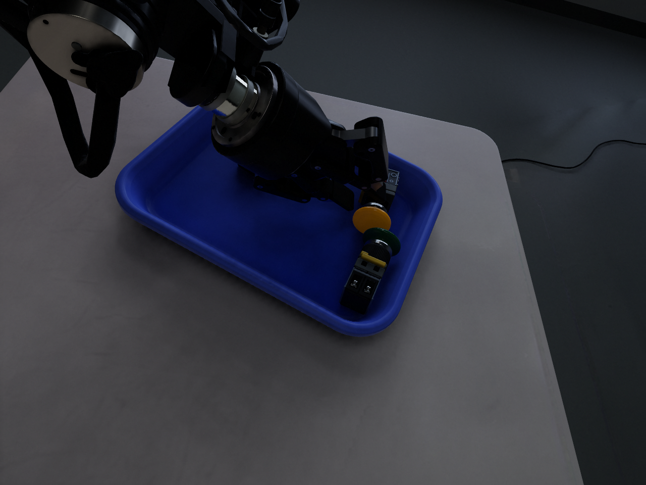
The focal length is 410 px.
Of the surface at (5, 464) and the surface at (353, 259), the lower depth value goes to the surface at (5, 464).
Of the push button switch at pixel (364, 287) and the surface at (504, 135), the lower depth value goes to the push button switch at pixel (364, 287).
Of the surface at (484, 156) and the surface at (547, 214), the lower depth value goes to the surface at (484, 156).
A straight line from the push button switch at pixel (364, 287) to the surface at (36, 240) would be 0.29 m long.
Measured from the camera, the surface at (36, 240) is 0.35 m away.
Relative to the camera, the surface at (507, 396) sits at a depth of 0.37 m.
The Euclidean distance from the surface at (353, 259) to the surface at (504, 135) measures 1.74 m.
